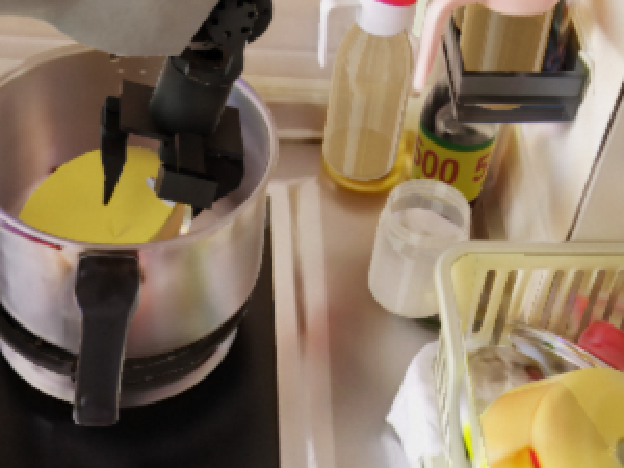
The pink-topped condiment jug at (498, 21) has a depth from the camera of 936 mm.
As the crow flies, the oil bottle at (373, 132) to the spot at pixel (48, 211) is 352 mm.
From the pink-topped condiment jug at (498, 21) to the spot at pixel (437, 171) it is 261 mm.
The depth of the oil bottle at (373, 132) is 1247 mm.
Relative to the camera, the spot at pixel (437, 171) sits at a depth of 1174 mm.
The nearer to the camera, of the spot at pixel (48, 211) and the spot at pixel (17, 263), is the spot at pixel (17, 263).
